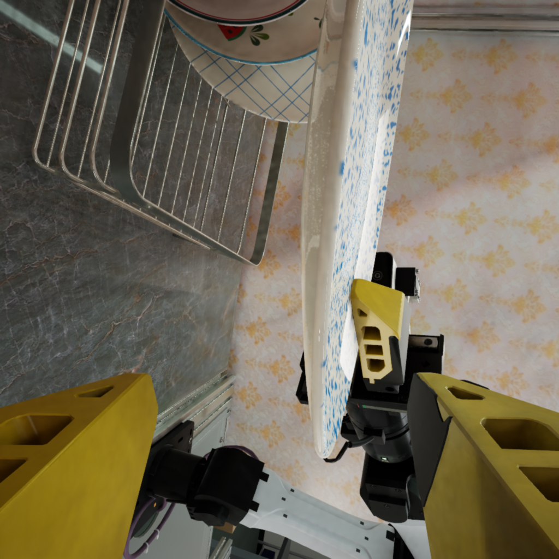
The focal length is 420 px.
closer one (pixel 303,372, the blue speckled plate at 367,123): The blue speckled plate at 367,123
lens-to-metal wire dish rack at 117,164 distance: 10.0 inches
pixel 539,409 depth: 2.9 inches
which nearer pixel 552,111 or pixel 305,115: Pixel 305,115
